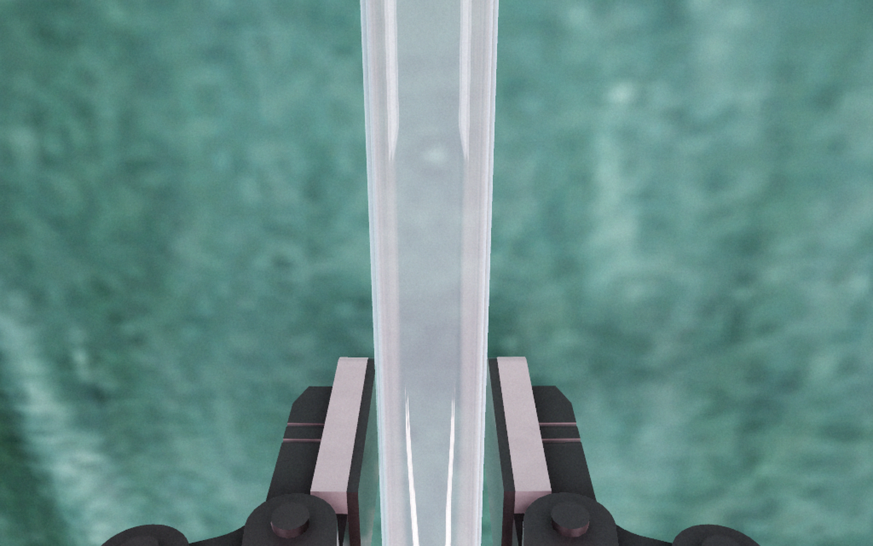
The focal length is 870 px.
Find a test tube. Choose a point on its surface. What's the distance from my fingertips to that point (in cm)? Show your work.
Where the fingertips would meet: pixel (432, 423), depth: about 15.2 cm
Test tube: pixel (452, 101), depth: about 11.6 cm
Forward = object depth - fingertip depth = 11.6 - 15.2 = -3.6 cm
Right of the fingertips: about 0.3 cm
Down from the fingertips: about -4.9 cm
Total distance = sqrt(forward^2 + right^2 + down^2) = sqrt((-3.6)^2 + 0.3^2 + (-4.9)^2) = 6.1 cm
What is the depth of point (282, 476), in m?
0.129
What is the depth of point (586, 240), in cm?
16.8
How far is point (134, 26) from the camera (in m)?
0.150
